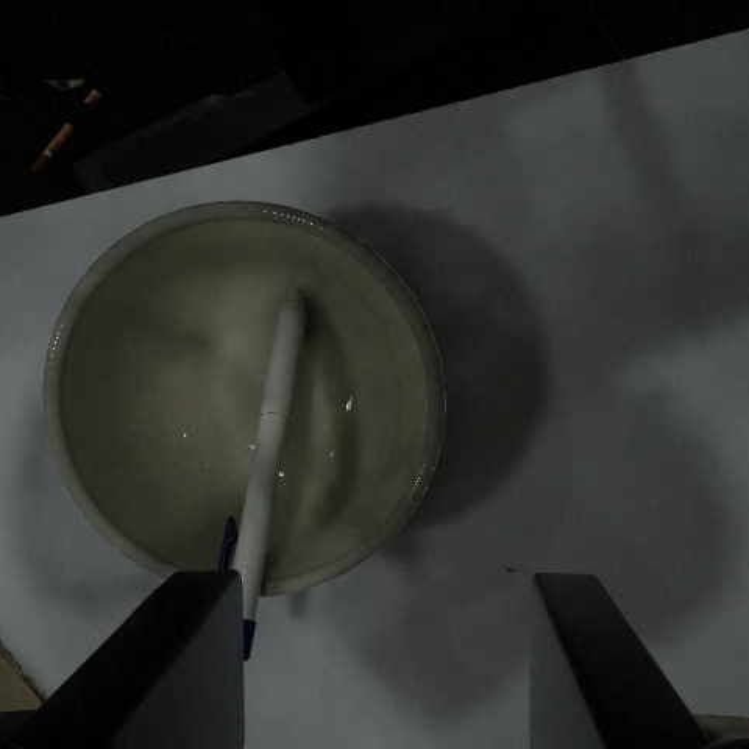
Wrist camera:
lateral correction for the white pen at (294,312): left
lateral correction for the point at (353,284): left
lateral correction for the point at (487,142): right
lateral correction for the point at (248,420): left
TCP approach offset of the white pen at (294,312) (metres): 0.206
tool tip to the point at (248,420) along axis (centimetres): 22.5
